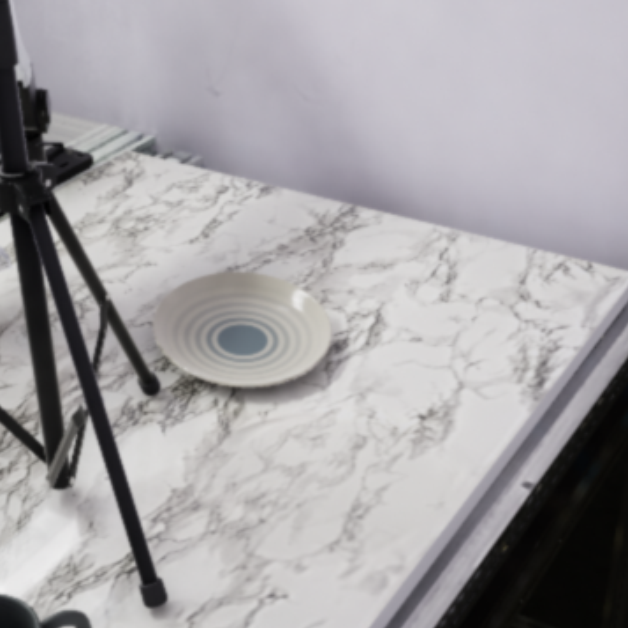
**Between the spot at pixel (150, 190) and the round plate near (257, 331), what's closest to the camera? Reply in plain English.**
The nearer to the camera, of the spot at pixel (150, 190) and the round plate near (257, 331), is the round plate near (257, 331).

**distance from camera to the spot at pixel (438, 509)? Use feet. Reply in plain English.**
The image puts the spot at pixel (438, 509) at a depth of 3.4 ft.

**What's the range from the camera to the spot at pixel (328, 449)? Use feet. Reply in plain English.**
The camera is separated from the spot at pixel (328, 449) by 3.7 ft.

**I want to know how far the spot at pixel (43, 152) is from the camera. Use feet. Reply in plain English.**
The z-distance from the camera to the spot at pixel (43, 152) is 5.2 ft.

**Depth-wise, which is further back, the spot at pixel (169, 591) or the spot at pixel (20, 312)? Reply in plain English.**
Between the spot at pixel (169, 591) and the spot at pixel (20, 312), the object deeper in the scene is the spot at pixel (20, 312).

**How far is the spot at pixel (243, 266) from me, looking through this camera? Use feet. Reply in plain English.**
The image puts the spot at pixel (243, 266) at a depth of 4.6 ft.

